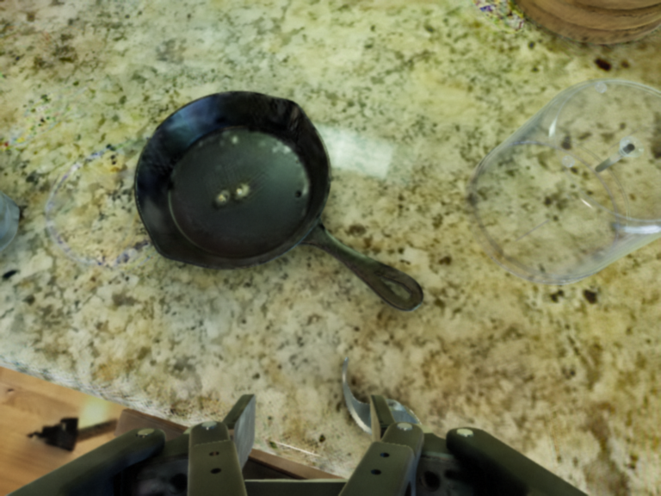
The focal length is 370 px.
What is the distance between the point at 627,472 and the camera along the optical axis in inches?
10.47

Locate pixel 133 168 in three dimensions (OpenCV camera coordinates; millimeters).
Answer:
(-177, -72, 330)

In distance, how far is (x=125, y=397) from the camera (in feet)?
0.90

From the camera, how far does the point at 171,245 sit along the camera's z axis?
286 millimetres

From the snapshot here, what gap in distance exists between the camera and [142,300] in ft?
0.97

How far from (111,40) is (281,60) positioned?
17.5 cm

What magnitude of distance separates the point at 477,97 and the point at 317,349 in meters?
0.28

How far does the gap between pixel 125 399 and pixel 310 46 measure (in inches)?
14.16

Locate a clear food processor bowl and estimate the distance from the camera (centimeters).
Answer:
(597, 184), 21.7 centimeters

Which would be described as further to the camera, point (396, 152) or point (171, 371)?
point (396, 152)

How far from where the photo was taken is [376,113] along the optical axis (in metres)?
0.35

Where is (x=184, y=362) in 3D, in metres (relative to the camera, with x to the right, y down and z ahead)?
(-0.113, 0.088, 0.283)

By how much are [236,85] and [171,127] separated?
3.32 inches

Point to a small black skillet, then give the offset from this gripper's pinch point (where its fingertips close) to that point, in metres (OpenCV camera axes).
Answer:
(198,201), offset (-0.106, -0.118, 0.148)

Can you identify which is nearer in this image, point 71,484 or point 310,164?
point 71,484

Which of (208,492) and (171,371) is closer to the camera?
(208,492)

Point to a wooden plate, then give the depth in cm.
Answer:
(596, 35), 36.8 cm

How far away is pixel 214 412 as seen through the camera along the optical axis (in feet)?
0.90

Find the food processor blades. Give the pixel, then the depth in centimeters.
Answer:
[360,411], 26.8 centimeters

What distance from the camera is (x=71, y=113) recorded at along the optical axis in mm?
345

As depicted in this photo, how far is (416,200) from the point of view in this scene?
0.33m
